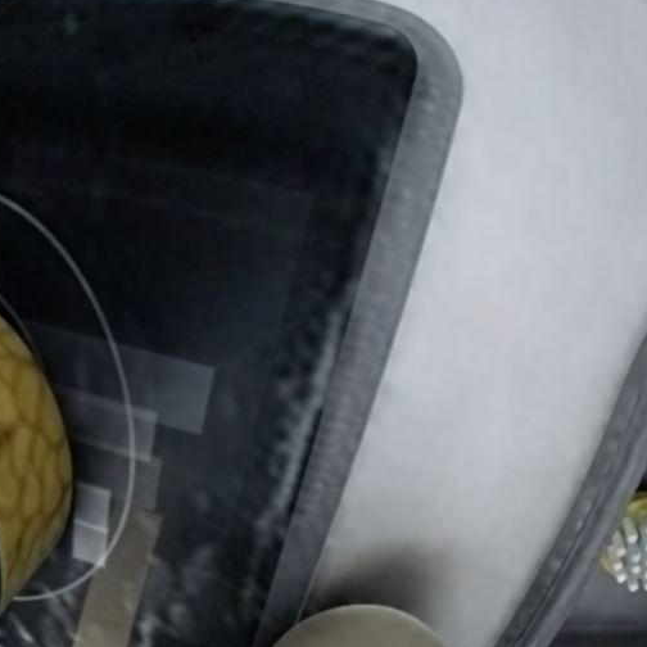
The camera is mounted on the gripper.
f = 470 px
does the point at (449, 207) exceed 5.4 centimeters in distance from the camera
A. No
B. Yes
B
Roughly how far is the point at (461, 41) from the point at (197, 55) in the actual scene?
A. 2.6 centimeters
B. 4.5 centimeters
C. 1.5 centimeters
B
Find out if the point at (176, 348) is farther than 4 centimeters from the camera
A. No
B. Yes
B
